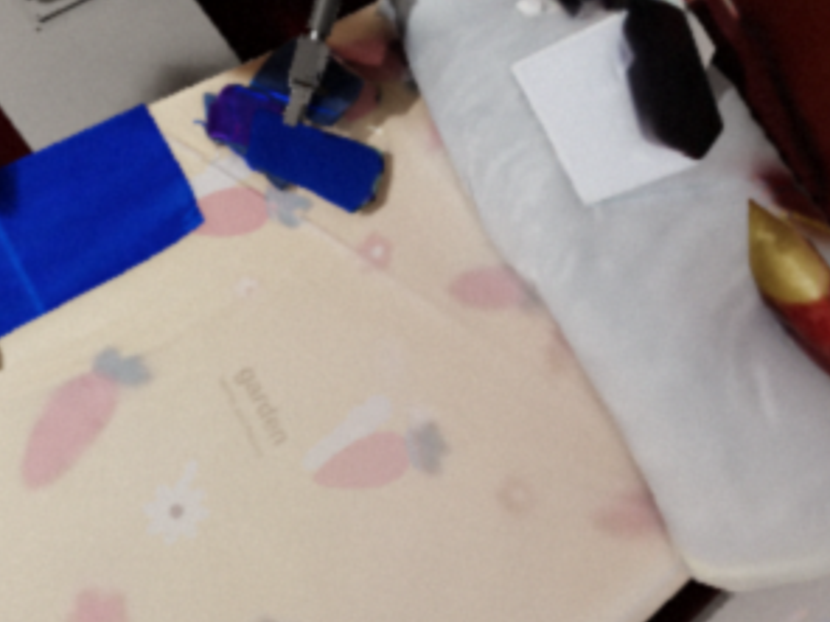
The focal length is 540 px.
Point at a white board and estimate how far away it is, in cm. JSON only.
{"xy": [587, 141], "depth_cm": 111.4}
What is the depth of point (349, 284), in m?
1.164
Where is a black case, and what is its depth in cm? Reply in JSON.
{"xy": [674, 93], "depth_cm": 107.7}
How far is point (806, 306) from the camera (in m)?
0.962
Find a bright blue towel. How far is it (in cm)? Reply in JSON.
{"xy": [1, 247], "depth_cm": 103.3}
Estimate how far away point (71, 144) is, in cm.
109.0
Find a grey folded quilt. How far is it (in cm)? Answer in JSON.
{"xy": [702, 396], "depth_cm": 109.5}
